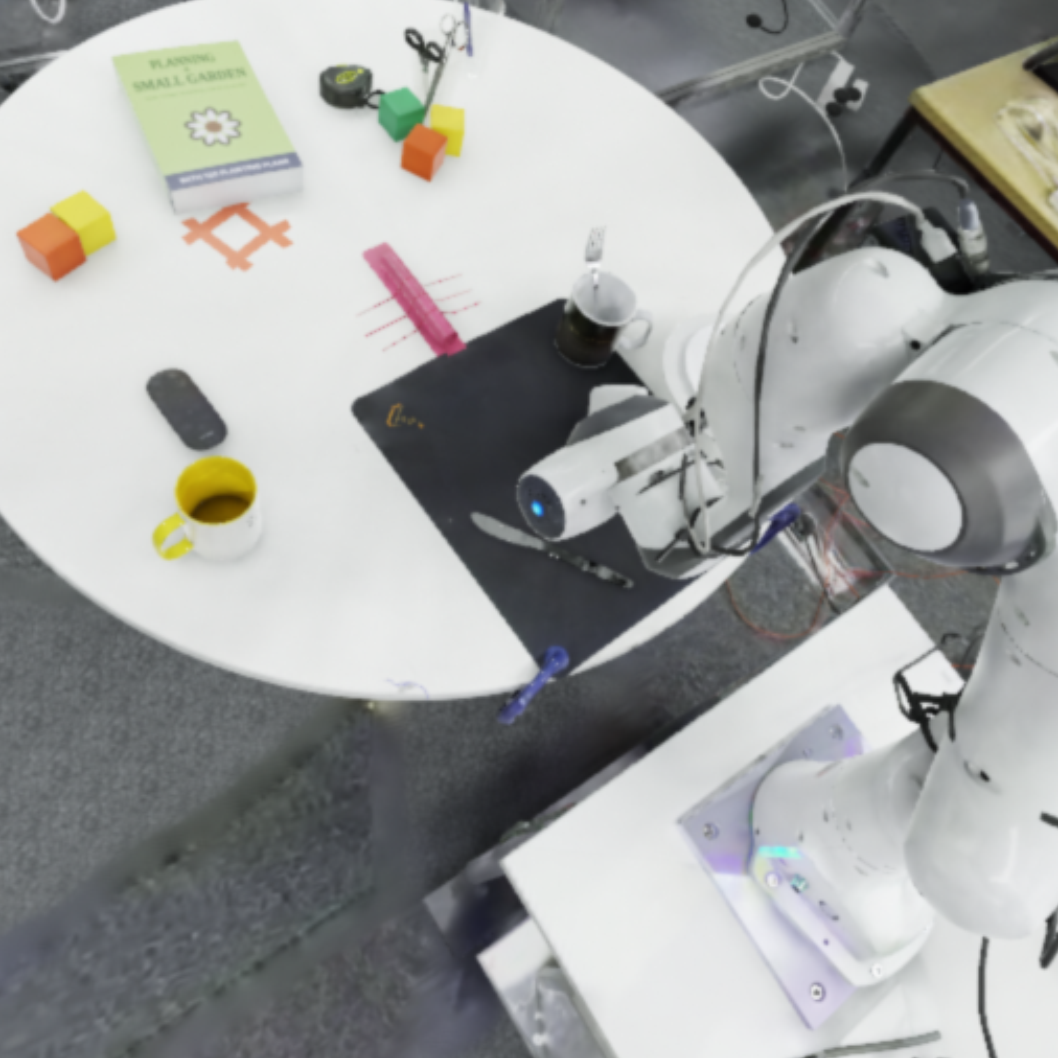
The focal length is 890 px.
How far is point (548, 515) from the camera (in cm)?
86.6
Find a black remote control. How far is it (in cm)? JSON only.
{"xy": [174, 402], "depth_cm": 105.5}
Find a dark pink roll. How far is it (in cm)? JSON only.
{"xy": [417, 312], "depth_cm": 120.2}
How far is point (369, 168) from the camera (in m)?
1.304
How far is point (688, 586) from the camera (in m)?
1.113
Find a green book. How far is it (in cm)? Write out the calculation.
Pixel: (195, 147)
Edge pixels: (146, 150), (267, 96)
Span in pixels = √((267 − 146)² + (150 − 96)²) = 133 px
Physical span ≈ 19.0 cm
Depth = focal length × physical span / span in pixels = 890 × 19.0 / 133 = 127.1 cm
